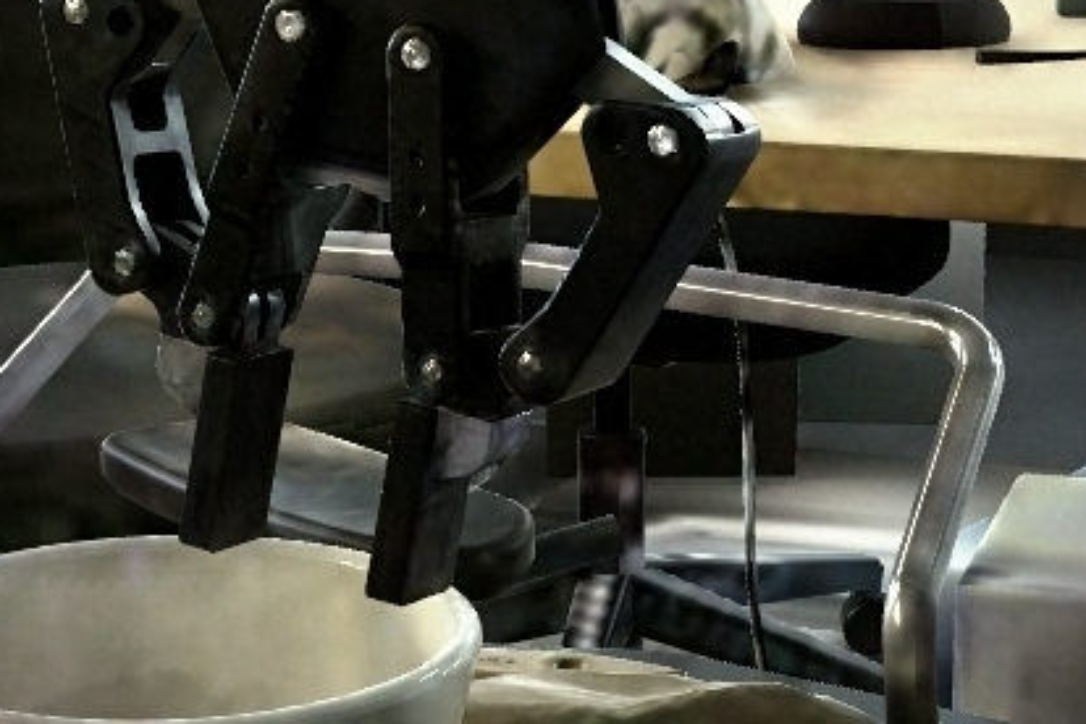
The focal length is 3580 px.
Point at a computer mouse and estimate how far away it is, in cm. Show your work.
Position in the image: (895, 14)
Opposite edges: (802, 9), (1004, 9)
Size in the image = 1004 − 802 = 202 px
Real size ≈ 10.2 cm
Distance from the camera = focal length × real size ÷ size in the image = 3580 × 10.2 ÷ 202 = 180.8 cm
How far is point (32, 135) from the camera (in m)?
2.47
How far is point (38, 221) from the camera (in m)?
2.47
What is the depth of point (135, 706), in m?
0.81
